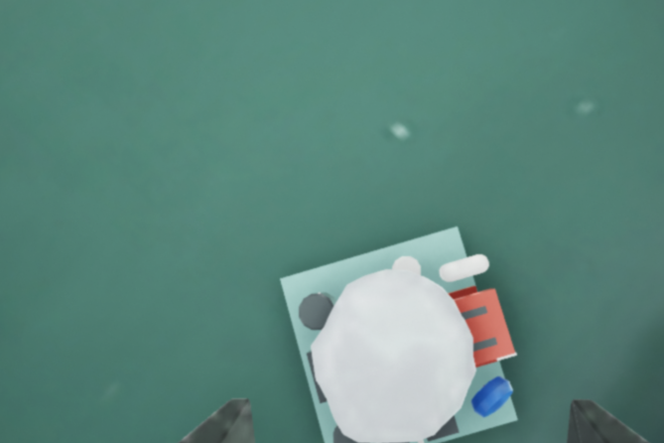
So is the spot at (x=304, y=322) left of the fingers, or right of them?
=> Confirmed: left.
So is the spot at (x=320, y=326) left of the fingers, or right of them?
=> Confirmed: left.
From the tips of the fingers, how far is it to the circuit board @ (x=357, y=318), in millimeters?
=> I'd put it at 34 mm.
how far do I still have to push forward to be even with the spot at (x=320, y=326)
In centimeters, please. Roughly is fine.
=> 4 cm or so.
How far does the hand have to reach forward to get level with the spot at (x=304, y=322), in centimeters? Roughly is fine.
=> 4 cm from the fingertips.
